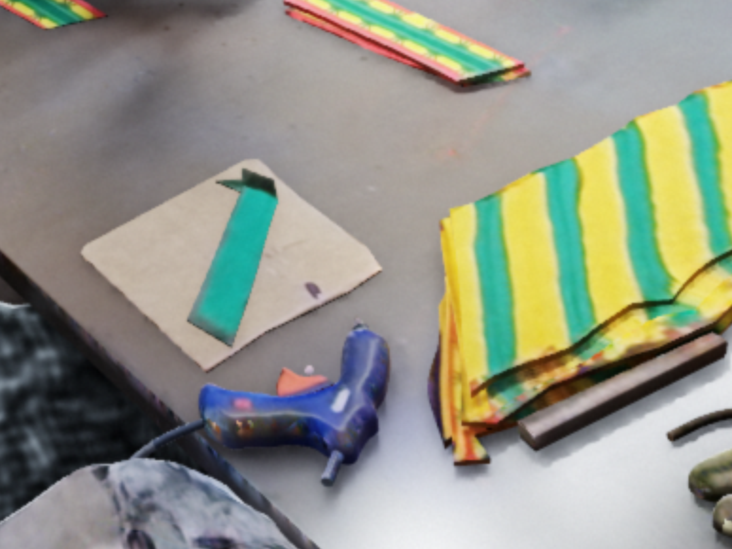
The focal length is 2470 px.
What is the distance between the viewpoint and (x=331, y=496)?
5.159 ft

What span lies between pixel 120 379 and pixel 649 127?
0.422 metres

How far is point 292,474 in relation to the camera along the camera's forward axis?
158.8 cm

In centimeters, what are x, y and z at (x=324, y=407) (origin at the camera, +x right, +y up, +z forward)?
(-2.7, -8.6, 159.6)

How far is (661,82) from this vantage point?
185.9cm

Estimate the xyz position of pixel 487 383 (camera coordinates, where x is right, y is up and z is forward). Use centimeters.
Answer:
(7.8, -7.0, 160.5)

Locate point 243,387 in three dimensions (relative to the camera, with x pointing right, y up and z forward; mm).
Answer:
(-82, -75, 1648)

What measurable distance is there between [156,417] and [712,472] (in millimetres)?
376

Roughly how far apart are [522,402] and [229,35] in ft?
1.556

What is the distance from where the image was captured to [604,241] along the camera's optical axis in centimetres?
169.4

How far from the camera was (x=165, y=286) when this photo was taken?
1.719 metres

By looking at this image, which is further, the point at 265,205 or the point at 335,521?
the point at 265,205

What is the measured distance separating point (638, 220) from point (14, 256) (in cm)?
44.1

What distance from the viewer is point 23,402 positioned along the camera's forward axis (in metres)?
1.807

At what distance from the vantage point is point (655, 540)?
5.028 feet

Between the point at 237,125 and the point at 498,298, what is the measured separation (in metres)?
0.294

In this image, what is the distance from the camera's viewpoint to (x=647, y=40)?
6.224 feet

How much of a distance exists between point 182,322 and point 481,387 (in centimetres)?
22.2

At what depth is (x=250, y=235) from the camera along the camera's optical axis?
1750 millimetres
